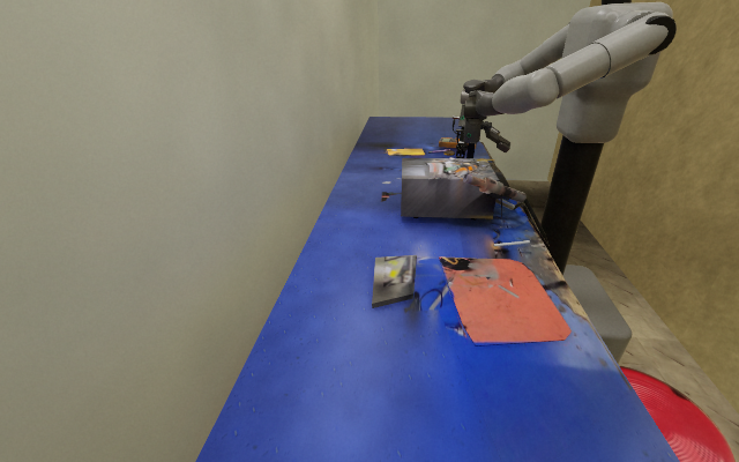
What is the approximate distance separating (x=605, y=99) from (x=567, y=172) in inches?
10.06

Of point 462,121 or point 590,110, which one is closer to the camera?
point 590,110

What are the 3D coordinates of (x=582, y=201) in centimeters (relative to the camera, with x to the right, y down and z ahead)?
(77.2, -10.7, 126.3)

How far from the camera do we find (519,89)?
87.7 centimetres

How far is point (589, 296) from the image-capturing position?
1507 mm

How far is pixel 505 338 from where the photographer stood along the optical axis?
2.129ft

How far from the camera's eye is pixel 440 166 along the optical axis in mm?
1034

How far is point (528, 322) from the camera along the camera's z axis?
2.242 ft

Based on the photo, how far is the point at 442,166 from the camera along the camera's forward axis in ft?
3.398

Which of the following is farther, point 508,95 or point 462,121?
point 462,121

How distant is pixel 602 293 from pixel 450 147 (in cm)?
94.2

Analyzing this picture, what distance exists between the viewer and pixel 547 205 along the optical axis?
133.5 centimetres

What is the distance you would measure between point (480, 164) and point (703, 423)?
870 millimetres

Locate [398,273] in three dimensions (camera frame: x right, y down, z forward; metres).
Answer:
(0.069, 0.098, 0.814)

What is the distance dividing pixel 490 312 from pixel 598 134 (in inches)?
31.07

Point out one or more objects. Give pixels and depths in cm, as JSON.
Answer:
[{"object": "dark grey box", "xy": [437, 202], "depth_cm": 101.9}, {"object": "red mat", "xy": [491, 304], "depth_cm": 73.2}]

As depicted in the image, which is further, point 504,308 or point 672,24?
point 672,24

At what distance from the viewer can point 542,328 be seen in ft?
2.196
